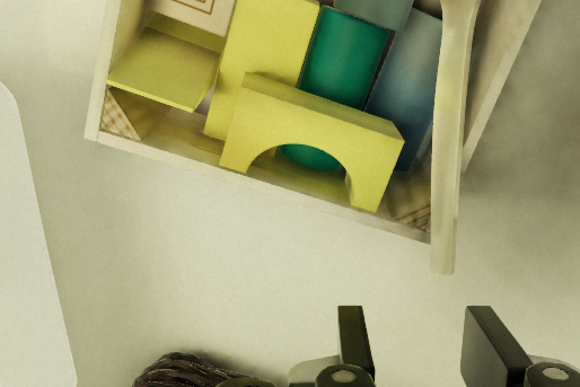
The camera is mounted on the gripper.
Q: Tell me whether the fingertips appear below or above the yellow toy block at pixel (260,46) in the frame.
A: below
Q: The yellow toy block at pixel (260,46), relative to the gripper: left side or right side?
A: left
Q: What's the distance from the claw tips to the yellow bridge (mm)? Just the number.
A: 82
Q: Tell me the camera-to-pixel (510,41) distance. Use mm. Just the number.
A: 200
